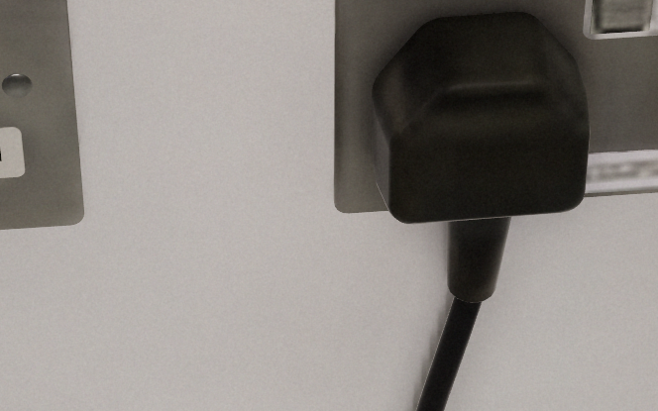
1. what's the real distance the point at x=191, y=309 to the point at x=218, y=157
Reply in plain English.
About 0.049 metres apart.
2. What depth would a depth sensor at the camera report for the point at x=443, y=345? Reply in plain English.
0.560 metres or so.
3. Quick check: how far is the point at x=443, y=345 from the point at x=533, y=243? Reply in plain English.
About 0.034 metres, straight-line.
4. How far away does the point at x=373, y=325 sit from the point where this was shot? Reply in plain English.
It's about 0.579 metres away.
5. Please tell me the depth of the point at x=533, y=243 as seen from the camera. Reply in plain English.
Somewhere near 0.566 metres.
